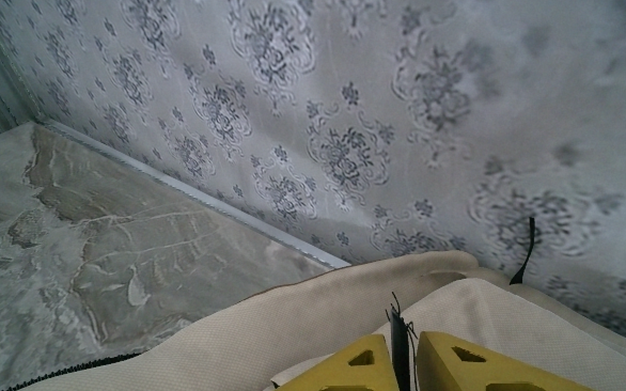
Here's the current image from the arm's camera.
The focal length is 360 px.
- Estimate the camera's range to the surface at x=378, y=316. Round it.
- 19 cm
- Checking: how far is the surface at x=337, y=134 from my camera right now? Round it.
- 24 cm
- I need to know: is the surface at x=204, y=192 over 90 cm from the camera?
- no
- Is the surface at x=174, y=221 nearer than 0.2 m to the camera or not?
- no
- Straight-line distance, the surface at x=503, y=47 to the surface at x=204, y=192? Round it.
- 31 cm
